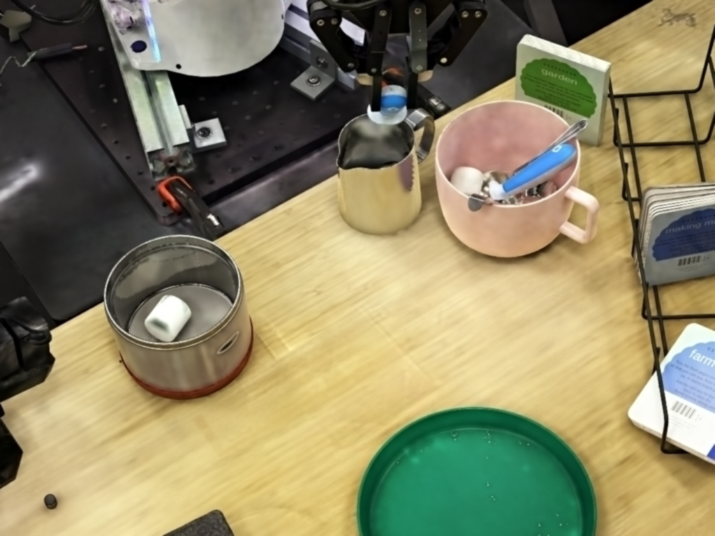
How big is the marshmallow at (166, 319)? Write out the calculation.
Physical span ≈ 3.9 cm
Edges: (154, 336), (181, 300)
Span in the image = √((181 - 154)² + (336 - 300)²) = 45 px
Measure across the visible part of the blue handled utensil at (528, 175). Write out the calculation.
Physical span ≈ 8.5 cm
Edges: (490, 196), (576, 150)
Span in the image = √((576 - 490)² + (196 - 150)²) = 98 px
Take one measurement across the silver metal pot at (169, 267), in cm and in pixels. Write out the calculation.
Physical span ≈ 14.0 cm
Edges: (155, 238), (207, 395)
Span in the image = √((207 - 155)² + (395 - 238)²) = 165 px
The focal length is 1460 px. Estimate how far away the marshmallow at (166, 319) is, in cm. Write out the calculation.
Distance from the camera = focal length · physical span / span in the image = 1460 · 3.9 / 45 = 126.5 cm
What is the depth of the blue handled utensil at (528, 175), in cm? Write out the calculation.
Distance from the camera = focal length · physical span / span in the image = 1460 · 8.5 / 98 = 126.6 cm
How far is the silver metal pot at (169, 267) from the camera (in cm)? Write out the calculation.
Distance from the camera = focal length · physical span / span in the image = 1460 · 14.0 / 165 = 123.9 cm
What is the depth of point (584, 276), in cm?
129.2
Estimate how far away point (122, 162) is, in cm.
144.8
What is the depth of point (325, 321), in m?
1.277
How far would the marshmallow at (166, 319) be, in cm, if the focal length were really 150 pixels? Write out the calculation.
Distance from the camera = focal length · physical span / span in the image = 150 · 3.9 / 45 = 13.0 cm
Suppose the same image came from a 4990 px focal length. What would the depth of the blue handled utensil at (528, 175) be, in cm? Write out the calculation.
Distance from the camera = focal length · physical span / span in the image = 4990 · 8.5 / 98 = 432.8 cm
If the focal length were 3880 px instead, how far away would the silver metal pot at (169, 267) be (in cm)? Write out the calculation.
Distance from the camera = focal length · physical span / span in the image = 3880 · 14.0 / 165 = 329.2 cm
